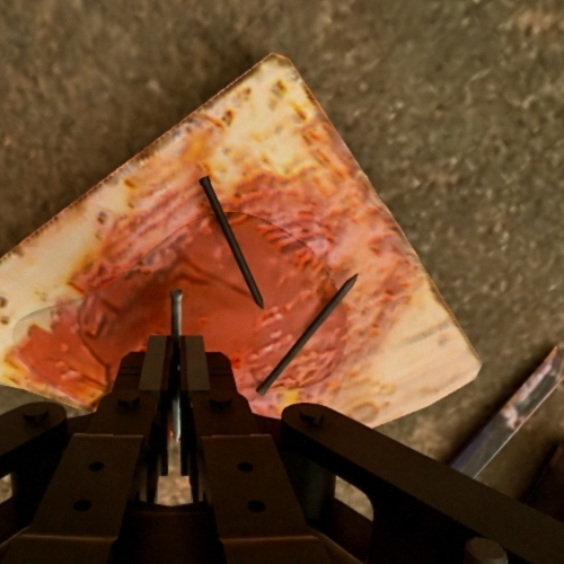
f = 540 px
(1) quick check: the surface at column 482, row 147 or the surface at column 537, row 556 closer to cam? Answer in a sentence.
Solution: The closer one is the surface at column 537, row 556.
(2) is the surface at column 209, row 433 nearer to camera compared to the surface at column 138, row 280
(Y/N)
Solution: Y
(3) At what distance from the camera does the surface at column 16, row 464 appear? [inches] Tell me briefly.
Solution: 3.6 in, roughly.
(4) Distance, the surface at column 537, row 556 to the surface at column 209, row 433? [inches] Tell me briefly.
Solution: Approximately 2.1 in.
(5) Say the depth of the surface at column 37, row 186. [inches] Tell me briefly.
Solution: 7.2 in or so.
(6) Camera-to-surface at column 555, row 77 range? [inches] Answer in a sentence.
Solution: I'd say 8.2 in.
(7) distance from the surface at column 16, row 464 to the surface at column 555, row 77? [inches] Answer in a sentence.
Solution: The distance is about 8.2 in.
